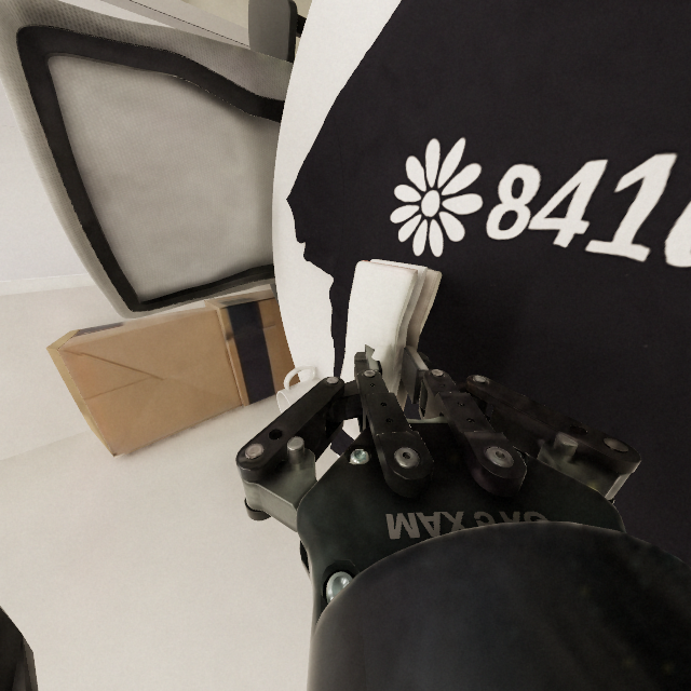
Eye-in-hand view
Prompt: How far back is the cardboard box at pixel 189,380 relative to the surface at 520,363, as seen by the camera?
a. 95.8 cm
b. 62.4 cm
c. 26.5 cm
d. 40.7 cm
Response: a. 95.8 cm

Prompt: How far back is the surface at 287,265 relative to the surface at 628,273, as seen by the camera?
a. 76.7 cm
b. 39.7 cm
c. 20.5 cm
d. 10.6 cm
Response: b. 39.7 cm

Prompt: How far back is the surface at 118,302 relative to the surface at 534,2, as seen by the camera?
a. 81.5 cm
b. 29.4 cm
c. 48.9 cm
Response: b. 29.4 cm

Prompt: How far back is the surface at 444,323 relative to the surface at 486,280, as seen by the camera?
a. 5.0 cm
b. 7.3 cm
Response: a. 5.0 cm

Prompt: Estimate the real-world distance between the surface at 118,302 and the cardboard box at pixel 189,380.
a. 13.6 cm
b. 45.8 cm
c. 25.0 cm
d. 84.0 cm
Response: d. 84.0 cm

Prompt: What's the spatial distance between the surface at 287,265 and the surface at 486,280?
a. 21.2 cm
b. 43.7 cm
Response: b. 43.7 cm

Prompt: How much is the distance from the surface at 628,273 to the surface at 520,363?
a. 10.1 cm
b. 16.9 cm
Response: a. 10.1 cm

